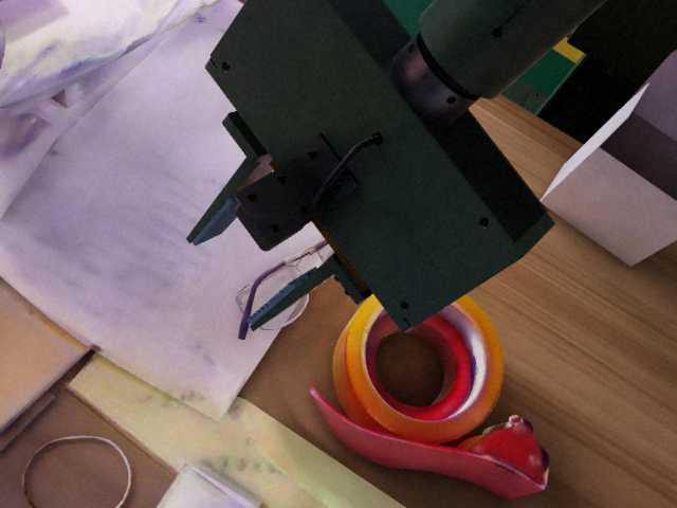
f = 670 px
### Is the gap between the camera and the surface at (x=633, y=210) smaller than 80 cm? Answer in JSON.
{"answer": true}

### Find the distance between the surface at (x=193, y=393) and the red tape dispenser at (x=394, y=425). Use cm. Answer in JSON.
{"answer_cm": 14}

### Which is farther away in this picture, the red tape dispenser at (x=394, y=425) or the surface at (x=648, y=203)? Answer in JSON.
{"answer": "surface at (x=648, y=203)"}

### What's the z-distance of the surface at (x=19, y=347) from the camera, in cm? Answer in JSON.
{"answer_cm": 46}

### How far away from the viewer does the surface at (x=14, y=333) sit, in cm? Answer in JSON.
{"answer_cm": 46}

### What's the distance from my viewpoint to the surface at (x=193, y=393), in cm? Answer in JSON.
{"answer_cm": 47}

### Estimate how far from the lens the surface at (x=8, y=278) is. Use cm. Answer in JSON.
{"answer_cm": 47}

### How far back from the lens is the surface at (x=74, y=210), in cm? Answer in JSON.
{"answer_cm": 50}

